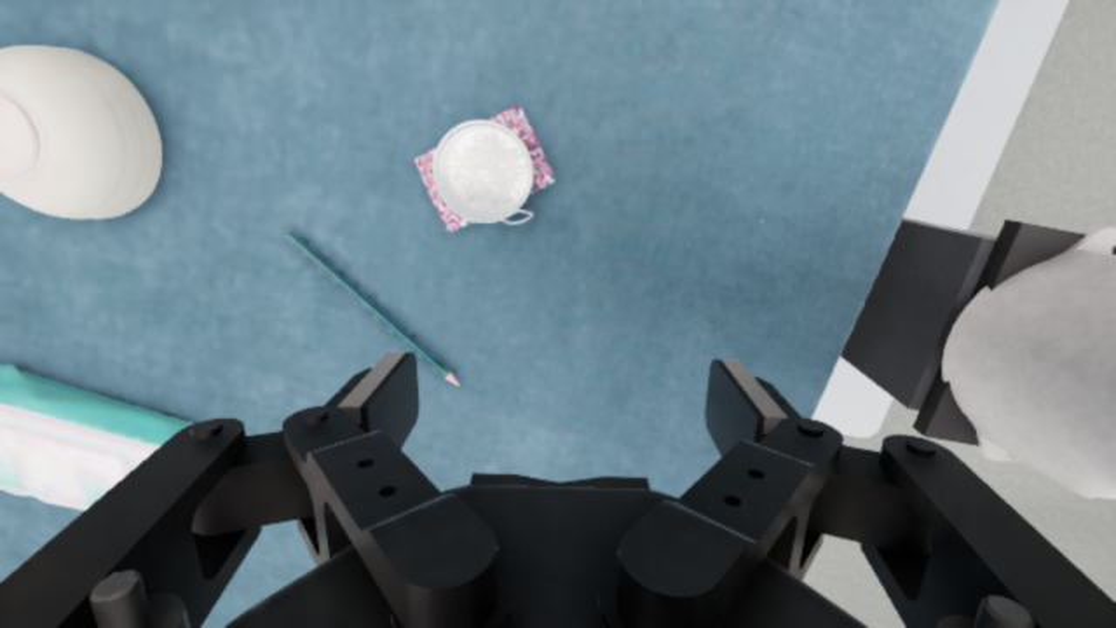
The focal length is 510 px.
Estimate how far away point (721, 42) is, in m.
0.333
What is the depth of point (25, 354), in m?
0.413
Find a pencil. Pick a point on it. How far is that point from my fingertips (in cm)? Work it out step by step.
Where the fingertips would meet: pixel (562, 378), depth ≈ 15.6 cm
Pencil: pixel (407, 337), depth ≈ 39.4 cm
Forward = object depth - fingertip depth = 39.4 - 15.6 = 23.8 cm
Right of the fingertips ≈ -11.7 cm
Down from the fingertips ≈ -0.1 cm
Straight-line distance = √(forward² + right² + down²) = √(23.8² + (-11.7)² + (-0.1)²) = 26.5 cm
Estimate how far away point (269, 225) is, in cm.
37.7
